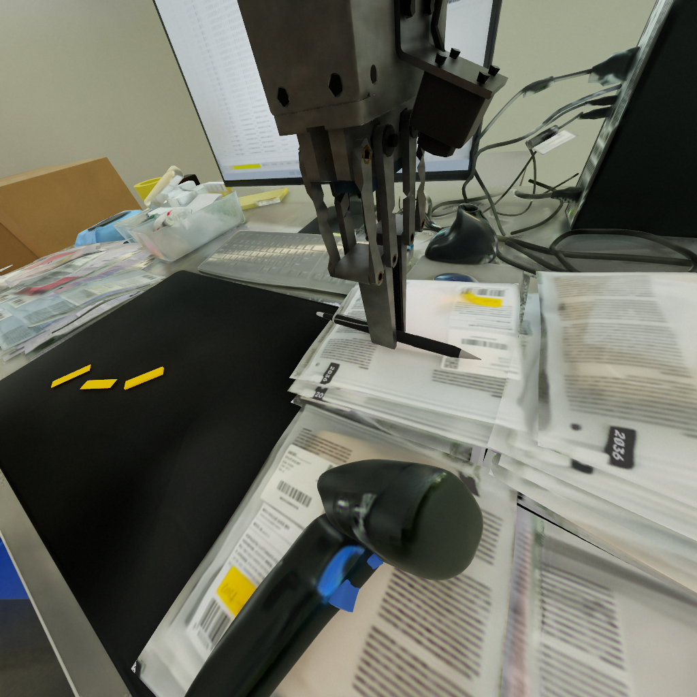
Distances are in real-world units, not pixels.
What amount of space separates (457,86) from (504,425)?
169 millimetres

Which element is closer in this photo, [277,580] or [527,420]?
[277,580]

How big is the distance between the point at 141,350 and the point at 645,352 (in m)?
0.569

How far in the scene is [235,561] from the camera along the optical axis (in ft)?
0.561

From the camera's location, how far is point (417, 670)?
4.79 inches

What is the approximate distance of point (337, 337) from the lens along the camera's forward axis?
0.252 meters

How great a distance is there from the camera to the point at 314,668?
124mm

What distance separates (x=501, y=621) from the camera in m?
0.130

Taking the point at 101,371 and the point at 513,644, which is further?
the point at 101,371

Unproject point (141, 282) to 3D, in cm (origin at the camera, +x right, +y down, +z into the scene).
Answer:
(-45.4, -14.6, 56.4)

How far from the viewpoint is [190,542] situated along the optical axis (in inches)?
8.55

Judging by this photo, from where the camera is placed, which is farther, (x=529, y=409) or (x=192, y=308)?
(x=192, y=308)

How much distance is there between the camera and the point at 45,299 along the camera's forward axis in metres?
0.499

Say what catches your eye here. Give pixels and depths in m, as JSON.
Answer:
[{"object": "black barcode scanner", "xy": [376, 507], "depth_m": 0.113}, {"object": "frosted organiser tray", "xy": [212, 222], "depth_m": 0.691}, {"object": "black pen", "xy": [408, 337], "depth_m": 0.208}]

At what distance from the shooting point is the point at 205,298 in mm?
491

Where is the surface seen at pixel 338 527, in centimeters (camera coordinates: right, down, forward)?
(-0.5, 9.3, 13.3)

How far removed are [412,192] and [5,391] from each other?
0.633m
